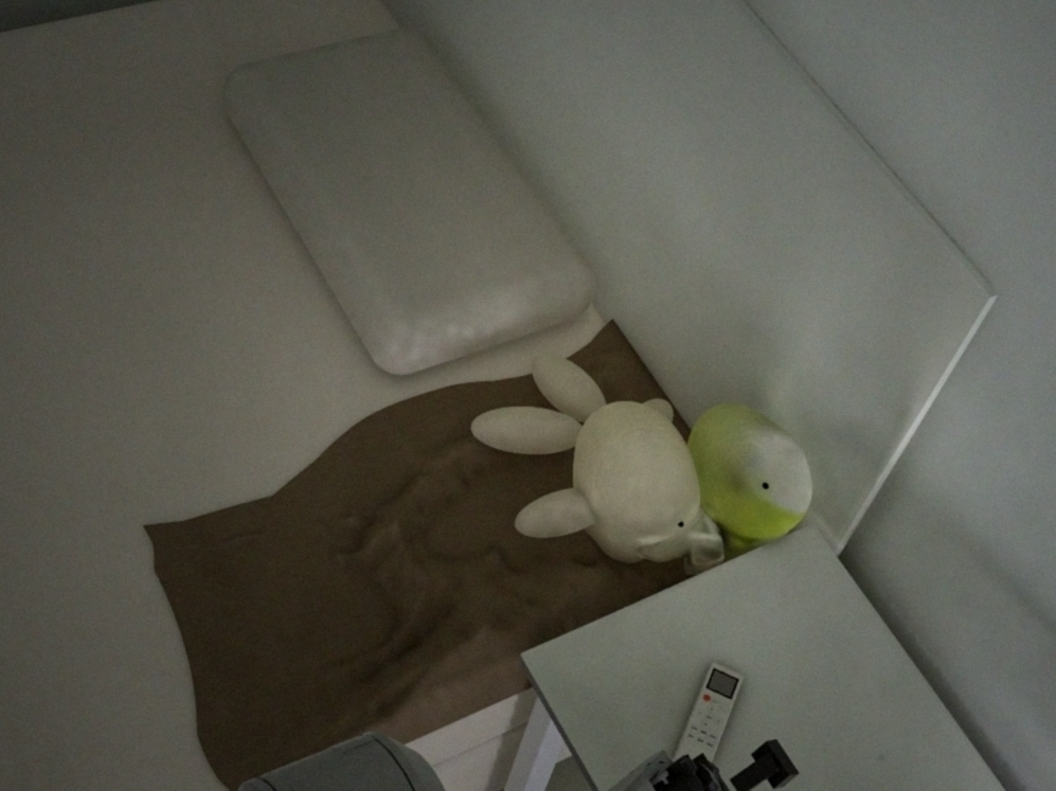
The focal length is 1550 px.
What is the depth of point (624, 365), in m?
2.388
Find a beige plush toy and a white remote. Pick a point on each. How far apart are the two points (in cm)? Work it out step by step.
Beige plush toy: pixel (628, 463), depth ≈ 201.7 cm
White remote: pixel (726, 681), depth ≈ 192.0 cm
Gap across the image ≈ 28.9 cm
Depth gap = 201.7 - 192.0 = 9.7 cm
Total distance = √(gap across the image² + depth gap²) = √(28.9² + 9.7²) = 30.5 cm
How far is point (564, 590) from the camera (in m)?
2.051
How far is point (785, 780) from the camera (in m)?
1.589
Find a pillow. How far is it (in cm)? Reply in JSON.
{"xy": [350, 138], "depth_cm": 245.8}
